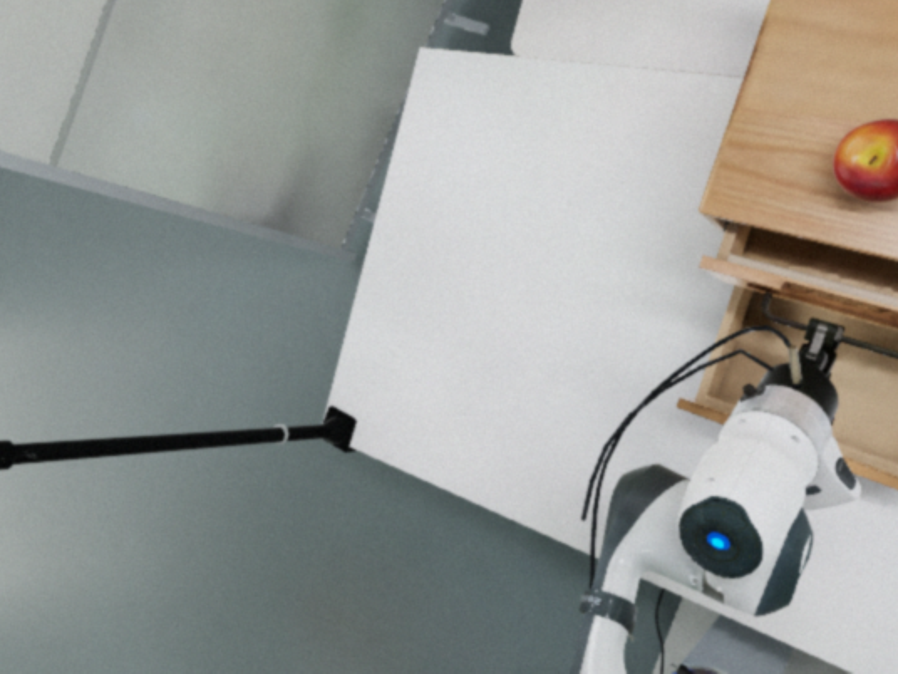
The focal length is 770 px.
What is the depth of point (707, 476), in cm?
64.5
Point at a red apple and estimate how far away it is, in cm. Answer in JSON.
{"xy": [878, 158], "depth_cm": 74.2}
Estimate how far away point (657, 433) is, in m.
1.22
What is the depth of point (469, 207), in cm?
142.8
